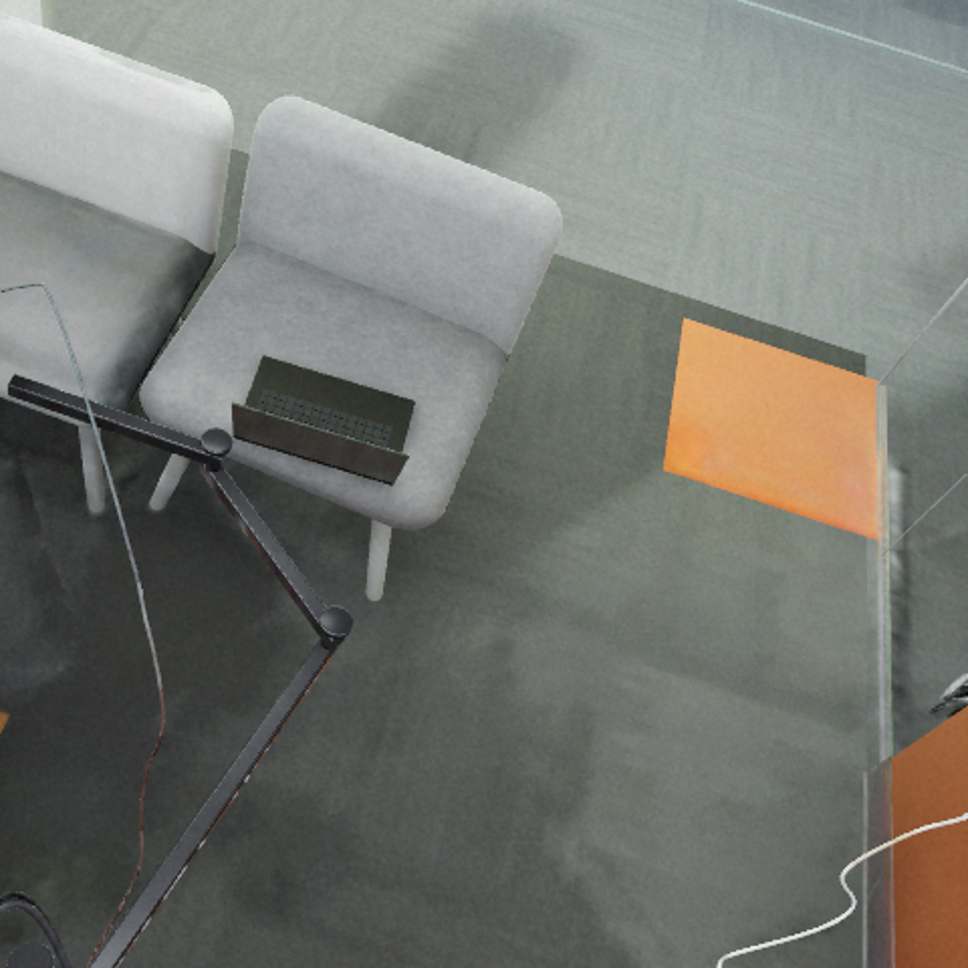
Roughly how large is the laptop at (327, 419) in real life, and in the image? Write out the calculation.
Real size ~ 33.9 cm
Endpoints: (248, 396), (405, 443)
Size in pixels = sqrt((405 - 248)**2 + (443 - 396)**2) = 164 px
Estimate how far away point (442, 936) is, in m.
2.288
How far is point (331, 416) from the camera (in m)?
2.395
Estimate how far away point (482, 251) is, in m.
2.466
